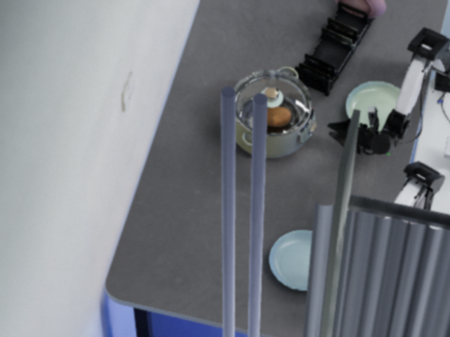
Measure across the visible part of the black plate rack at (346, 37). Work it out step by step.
Actual size ≈ 11.3 cm
Opposite edges: (320, 39), (350, 57)
Apparent size = √((350 - 320)² + (57 - 39)²) = 35 px
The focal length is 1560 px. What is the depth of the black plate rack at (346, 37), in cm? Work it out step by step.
Distance from the camera = focal length × actual size / apparent size = 1560 × 11.3 / 35 = 503.7 cm
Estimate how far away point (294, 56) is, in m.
4.884
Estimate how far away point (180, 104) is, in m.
4.757
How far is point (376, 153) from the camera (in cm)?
448.9
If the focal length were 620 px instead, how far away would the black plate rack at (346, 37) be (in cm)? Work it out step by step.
Distance from the camera = focal length × actual size / apparent size = 620 × 11.3 / 35 = 200.2 cm
